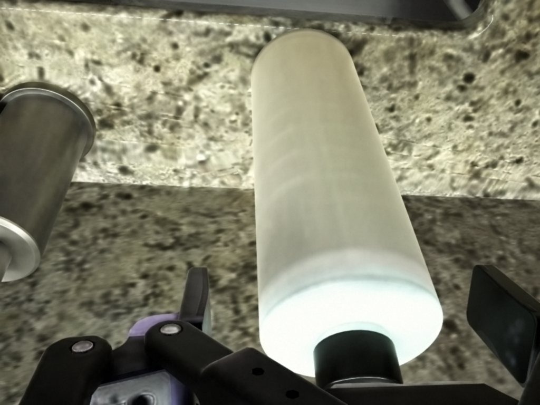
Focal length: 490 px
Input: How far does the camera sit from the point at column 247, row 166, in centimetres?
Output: 33.5 cm
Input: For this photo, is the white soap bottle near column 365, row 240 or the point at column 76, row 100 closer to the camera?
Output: The white soap bottle near column 365, row 240
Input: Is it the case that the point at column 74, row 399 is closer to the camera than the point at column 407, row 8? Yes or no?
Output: Yes
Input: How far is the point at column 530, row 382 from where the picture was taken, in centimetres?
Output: 9.0 cm
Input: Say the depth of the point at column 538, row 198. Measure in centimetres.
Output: 37.0 cm
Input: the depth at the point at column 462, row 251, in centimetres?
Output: 32.3 cm
